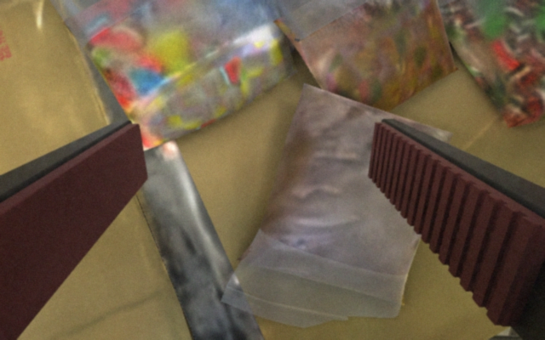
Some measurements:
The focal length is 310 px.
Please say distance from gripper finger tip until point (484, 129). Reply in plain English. From the fingertips, the distance to point (484, 129) comes to 8.7 inches.
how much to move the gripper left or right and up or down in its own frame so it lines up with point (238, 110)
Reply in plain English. The sideways and vertical offset from the gripper's axis to point (238, 110) is 0.7 inches left and 0.6 inches down.
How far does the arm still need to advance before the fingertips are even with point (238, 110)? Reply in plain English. Moving straight along its axis, the tool tip reaches the level of point (238, 110) after 5.4 inches.
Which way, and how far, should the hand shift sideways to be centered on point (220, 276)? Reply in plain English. Seen from the wrist camera, point (220, 276) is offset from the fingertips by 1.2 inches left.
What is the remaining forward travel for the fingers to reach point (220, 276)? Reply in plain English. Only counting the approach direction, point (220, 276) is forward of the fingertip plane by 2.8 inches.
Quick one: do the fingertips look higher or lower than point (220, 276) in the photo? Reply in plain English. In the photo, the fingertips appear higher than point (220, 276).
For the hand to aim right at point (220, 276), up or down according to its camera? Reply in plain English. As shown by the wrist cam, the gripper reaches point (220, 276) in aim by moving down.
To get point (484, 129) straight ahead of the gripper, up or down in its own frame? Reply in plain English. To aim directly at point (484, 129), the end effector must shift, in its own frame, down.
